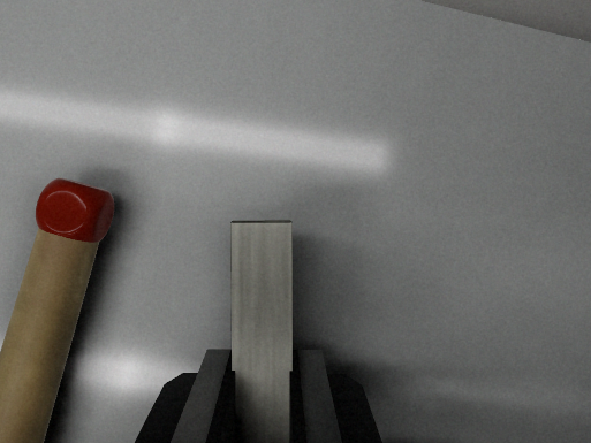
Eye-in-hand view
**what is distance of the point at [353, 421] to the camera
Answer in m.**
0.078m.

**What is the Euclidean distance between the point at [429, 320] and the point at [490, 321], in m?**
0.014m.

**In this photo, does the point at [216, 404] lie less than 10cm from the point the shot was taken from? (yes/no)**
Yes.

